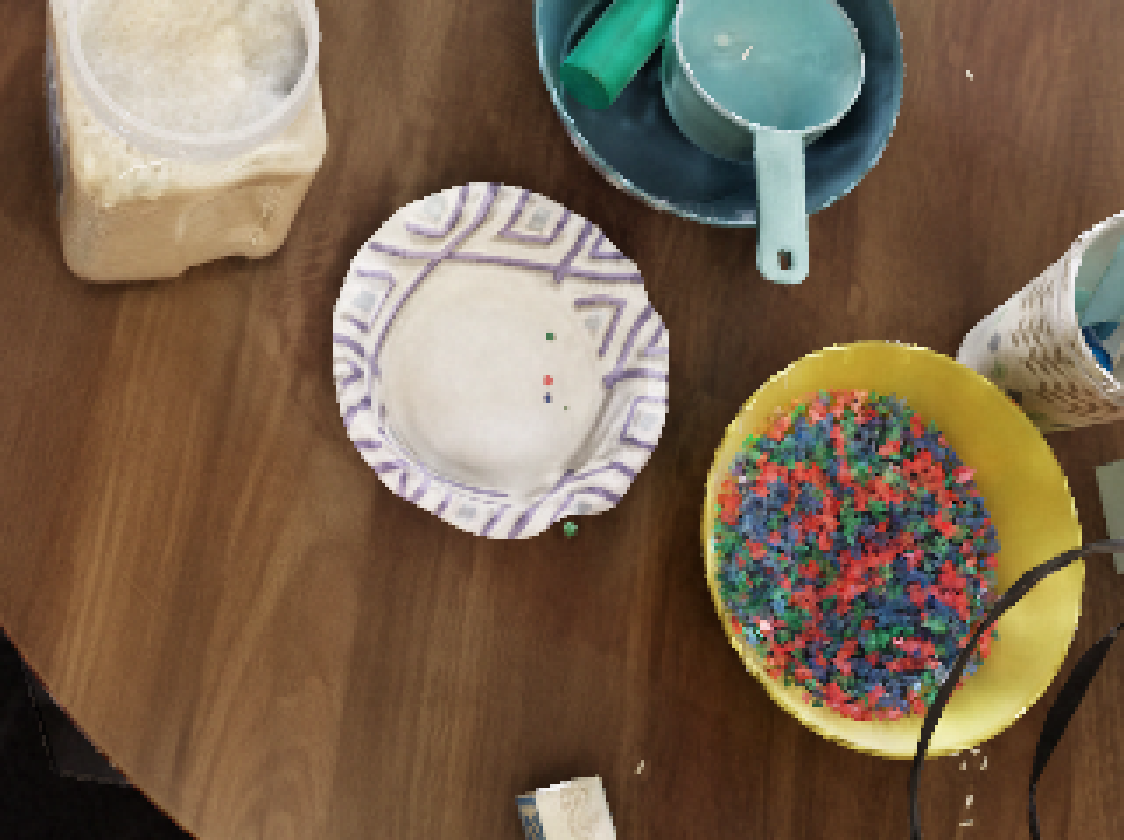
The white patterned bowl seen at (540, 344): how wide? Give it in mm.
Looks like 151 mm.
